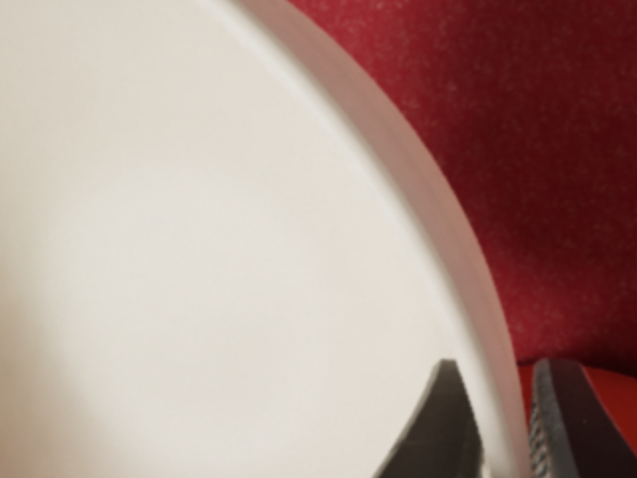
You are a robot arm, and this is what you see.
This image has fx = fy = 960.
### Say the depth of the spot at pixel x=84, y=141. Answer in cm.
17.2 cm

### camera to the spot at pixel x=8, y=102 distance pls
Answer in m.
0.166 m

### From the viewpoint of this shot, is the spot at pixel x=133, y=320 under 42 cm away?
yep

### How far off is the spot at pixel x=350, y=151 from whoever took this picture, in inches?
3.2 in

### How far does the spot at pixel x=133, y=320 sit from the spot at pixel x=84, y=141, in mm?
34 mm

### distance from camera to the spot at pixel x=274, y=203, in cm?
16.4 cm

